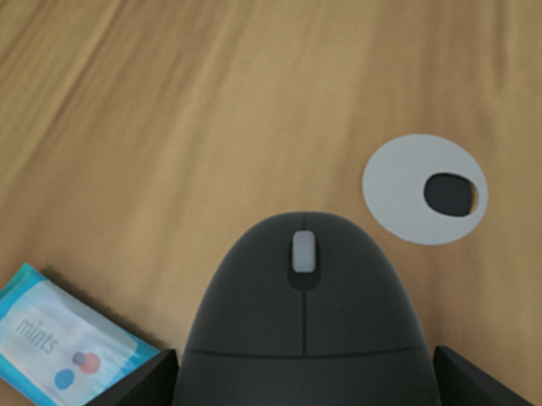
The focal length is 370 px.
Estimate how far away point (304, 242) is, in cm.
10.0
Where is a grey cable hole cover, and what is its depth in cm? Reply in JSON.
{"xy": [383, 183], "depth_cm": 20.5}
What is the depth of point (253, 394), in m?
0.076
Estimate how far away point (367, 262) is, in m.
0.103
